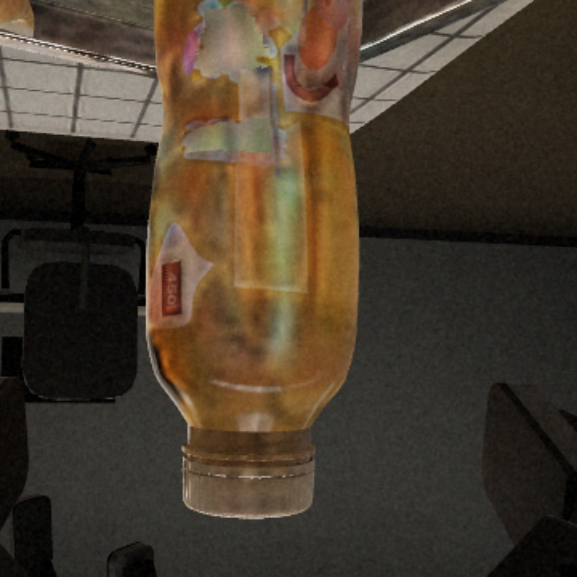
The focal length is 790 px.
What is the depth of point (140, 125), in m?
0.496
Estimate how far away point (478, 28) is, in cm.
33.2
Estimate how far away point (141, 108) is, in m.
0.458
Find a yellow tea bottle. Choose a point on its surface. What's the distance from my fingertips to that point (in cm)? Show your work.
Where the fingertips would meet: at (257, 414), depth ~ 15.3 cm
Yellow tea bottle: at (266, 106), depth ~ 21.7 cm
Forward = object depth - fingertip depth = 21.7 - 15.3 = 6.4 cm
Right of the fingertips ~ 0.2 cm
Down from the fingertips ~ -7.4 cm
Straight-line distance = sqrt(forward**2 + right**2 + down**2) = sqrt(6.4**2 + 0.2**2 + (-7.4)**2) = 9.8 cm
